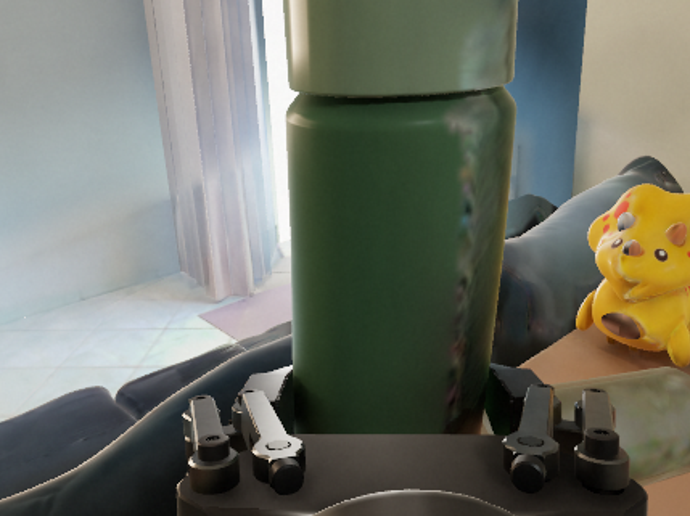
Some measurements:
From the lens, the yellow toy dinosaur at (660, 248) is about 42.9 cm away.
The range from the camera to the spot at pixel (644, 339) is 45.6 cm.
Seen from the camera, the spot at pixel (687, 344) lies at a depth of 45.8 cm.
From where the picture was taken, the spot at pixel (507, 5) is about 14.9 cm away.
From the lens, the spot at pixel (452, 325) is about 17.0 cm away.
